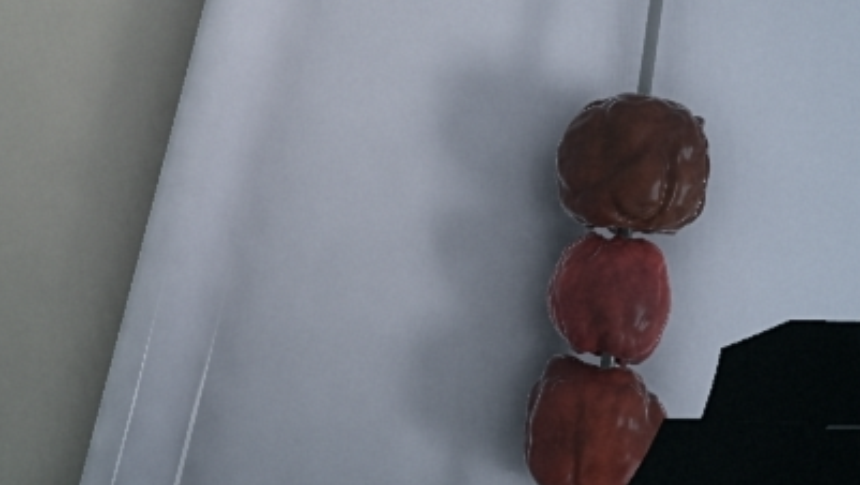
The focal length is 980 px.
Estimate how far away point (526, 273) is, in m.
0.197
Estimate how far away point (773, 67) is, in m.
0.203
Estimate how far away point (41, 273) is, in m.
0.204
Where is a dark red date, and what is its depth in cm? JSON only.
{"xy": [631, 153], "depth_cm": 17.5}
